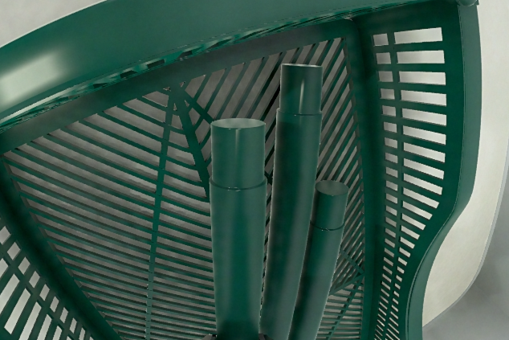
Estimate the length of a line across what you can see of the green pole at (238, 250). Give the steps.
Physical size ≈ 2.0 cm
Endpoints: (211, 250), (264, 250)
Size in the image = 264 − 211 = 53 px
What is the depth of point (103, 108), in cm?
12.1
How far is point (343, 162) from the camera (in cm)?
16.5
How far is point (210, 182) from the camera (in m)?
0.105
